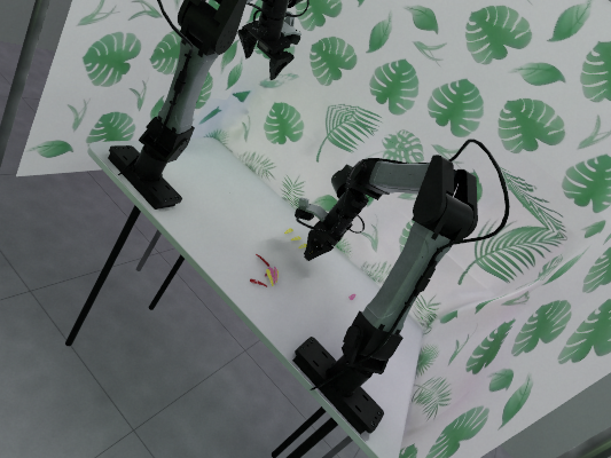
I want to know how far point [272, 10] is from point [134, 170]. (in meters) My estimate is 0.467 m.
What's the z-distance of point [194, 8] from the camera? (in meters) Its depth is about 0.768 m.
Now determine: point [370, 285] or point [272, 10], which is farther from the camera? My answer is point [370, 285].
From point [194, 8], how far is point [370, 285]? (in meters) About 0.847 m, straight-line.
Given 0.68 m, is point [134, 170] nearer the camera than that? no
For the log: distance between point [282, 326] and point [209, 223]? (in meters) About 0.309 m apart.
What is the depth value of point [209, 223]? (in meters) 1.035 m, roughly.
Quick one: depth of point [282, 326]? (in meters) It's roughly 0.909 m from the lens.
